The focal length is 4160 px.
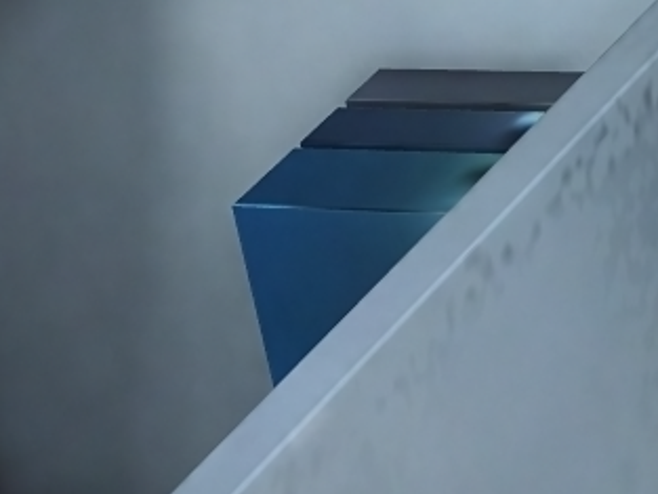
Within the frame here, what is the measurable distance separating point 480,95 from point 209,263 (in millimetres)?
144

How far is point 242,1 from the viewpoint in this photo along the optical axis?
1.288 metres

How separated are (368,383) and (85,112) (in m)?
0.422

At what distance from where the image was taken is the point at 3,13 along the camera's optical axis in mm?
1336

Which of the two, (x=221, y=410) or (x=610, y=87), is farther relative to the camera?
(x=221, y=410)

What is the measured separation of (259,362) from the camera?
4.440ft

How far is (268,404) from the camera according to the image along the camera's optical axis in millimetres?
920

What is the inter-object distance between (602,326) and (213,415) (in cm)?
35.7

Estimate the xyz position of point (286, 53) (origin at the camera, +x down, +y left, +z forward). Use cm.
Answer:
(-6.0, 1.3, 129.0)

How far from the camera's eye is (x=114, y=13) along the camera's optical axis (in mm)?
1315

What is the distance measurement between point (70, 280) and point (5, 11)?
9.7cm

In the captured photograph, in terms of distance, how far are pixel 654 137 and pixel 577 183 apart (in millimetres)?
45

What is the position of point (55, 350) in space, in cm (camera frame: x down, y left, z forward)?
(3.4, 9.1, 139.3)

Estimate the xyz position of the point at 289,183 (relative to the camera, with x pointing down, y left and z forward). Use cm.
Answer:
(-1.8, 1.2, 120.7)

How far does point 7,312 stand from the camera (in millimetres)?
1395

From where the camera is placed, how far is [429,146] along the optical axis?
121.2cm

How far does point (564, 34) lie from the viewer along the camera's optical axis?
123.8cm

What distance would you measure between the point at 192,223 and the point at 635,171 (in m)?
0.316

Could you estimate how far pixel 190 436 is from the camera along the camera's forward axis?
138.2 centimetres
